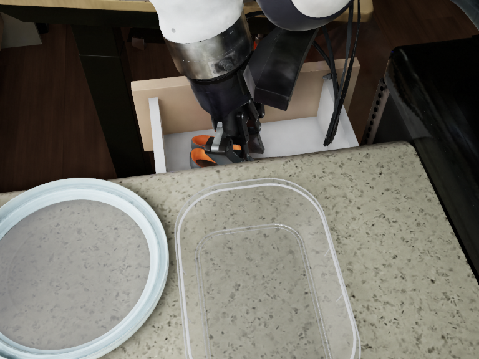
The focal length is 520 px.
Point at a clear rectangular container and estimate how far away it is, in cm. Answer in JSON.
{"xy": [262, 288], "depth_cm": 47.6}
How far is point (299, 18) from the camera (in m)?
0.43
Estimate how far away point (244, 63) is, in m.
0.56
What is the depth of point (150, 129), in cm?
74.3
